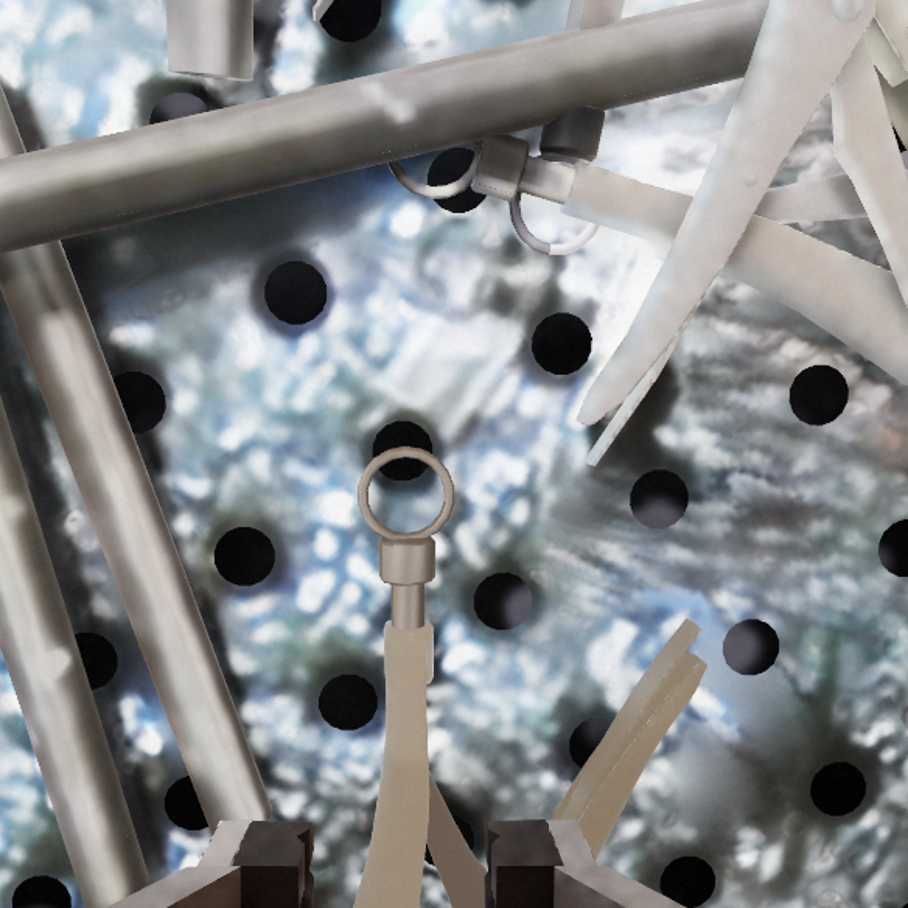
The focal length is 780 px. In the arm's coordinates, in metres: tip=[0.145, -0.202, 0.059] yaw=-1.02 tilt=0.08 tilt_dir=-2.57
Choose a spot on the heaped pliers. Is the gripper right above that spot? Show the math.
Heaped pliers: pixel (569, 140)
Going straight down, the gripper lands at: (402, 693)
Error right in the picture: about 0.040 m
Error up in the picture: about 0.136 m
Picture right, in the arm's axes = (cos(yaw), sin(yaw)) = (cos(-1.02), sin(-1.02)) = (0.523, -0.852)
Picture up, in the arm's axes = (-sin(yaw), cos(yaw)) = (0.852, 0.523)
Move = error right * picture right + error up * picture up = 0.040 * (0.523, -0.852) + 0.136 * (0.852, 0.523) = (0.137, 0.037) m
Goal = tip + move = (0.145, -0.202) + (0.137, 0.037) = (0.282, -0.165) m
Length of the move = sqrt(0.137^2 + 0.037^2) = 0.142 m
Lined up (within 0.02 m)? 0.142 >= 0.02, so no
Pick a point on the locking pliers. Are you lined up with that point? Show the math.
Locking pliers: pixel (397, 846)
Going straight down, the gripper lands at: (402, 693)
Error right in the picture: about -0.002 m
Error up in the picture: about -0.042 m
Picture right, in the arm's axes = (cos(yaw), sin(yaw)) = (cos(-1.02), sin(-1.02)) = (0.523, -0.852)
Picture up, in the arm's axes = (-sin(yaw), cos(yaw)) = (0.852, 0.523)
Move = error right * picture right + error up * picture up = -0.002 * (0.523, -0.852) + (-0.042) * (0.852, 0.523) = (-0.037, -0.020) m
Goal = tip + move = (0.145, -0.202) + (-0.037, -0.020) = (0.108, -0.222) m
Length of the move = sqrt((-0.037)^2 + (-0.020)^2) = 0.042 m
Lined up (within 0.02 m)? 0.042 >= 0.02, so no
